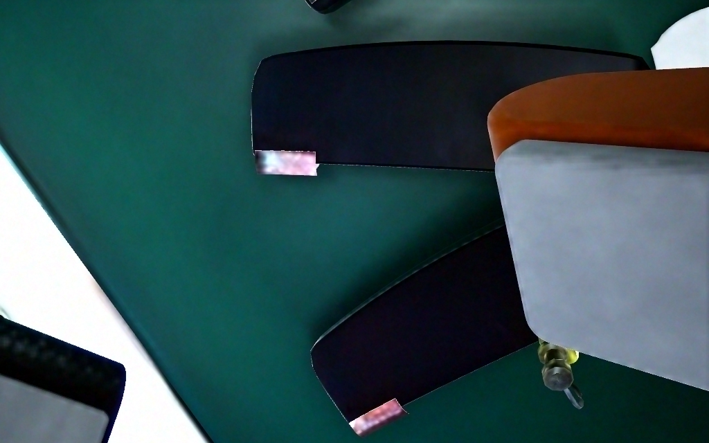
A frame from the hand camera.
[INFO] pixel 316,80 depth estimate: 15.1 inches.
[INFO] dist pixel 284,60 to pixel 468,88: 3.6 inches.
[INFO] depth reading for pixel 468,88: 14.4 inches.
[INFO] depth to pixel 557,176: 2.8 inches.
